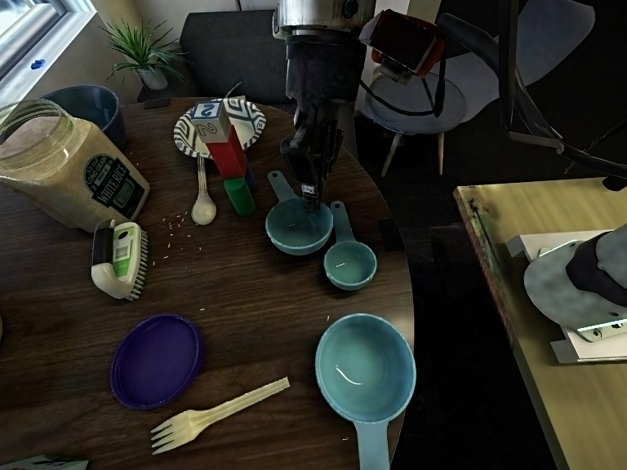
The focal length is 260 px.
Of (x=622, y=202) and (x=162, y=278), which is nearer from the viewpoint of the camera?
(x=162, y=278)

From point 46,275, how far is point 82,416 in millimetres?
199

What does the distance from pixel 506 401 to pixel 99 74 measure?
237.4cm

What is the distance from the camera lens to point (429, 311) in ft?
4.42

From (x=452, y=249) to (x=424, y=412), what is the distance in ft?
2.84

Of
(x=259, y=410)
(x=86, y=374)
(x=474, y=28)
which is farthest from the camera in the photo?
(x=86, y=374)

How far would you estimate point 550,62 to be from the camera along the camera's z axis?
4.149ft

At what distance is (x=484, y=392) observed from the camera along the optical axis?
117.1 centimetres

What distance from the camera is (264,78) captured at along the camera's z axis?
1412mm

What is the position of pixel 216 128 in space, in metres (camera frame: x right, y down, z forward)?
(-0.102, -0.112, 0.272)

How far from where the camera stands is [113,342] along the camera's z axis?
0.31 m

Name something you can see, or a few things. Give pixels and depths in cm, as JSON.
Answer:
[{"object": "purple lid", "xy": [143, 382], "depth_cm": 28.3}, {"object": "small teal measuring cup", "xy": [353, 271], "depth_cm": 33.1}, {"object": "teal container", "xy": [374, 367], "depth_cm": 27.9}, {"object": "beige utensil", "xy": [181, 423], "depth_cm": 25.3}, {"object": "green plant", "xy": [136, 54], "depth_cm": 100.5}]

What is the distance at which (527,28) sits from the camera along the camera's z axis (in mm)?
1308

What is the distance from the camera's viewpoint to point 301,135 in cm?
25.0

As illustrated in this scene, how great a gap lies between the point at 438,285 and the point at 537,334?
3.027ft

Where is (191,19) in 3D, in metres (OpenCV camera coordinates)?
(-0.636, -1.120, 1.344)

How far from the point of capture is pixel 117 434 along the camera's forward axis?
0.26 meters

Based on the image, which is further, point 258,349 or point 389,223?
point 389,223
